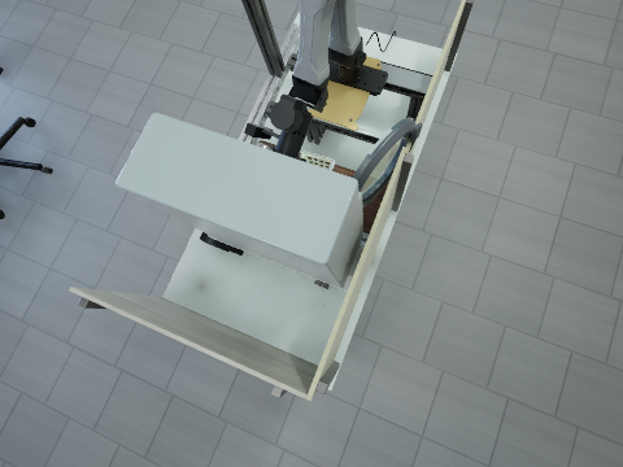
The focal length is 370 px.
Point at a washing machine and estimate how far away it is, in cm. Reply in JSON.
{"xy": [279, 230], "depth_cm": 55.9}
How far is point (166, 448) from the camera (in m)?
1.774
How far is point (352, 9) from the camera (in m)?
0.787
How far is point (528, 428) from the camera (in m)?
1.647
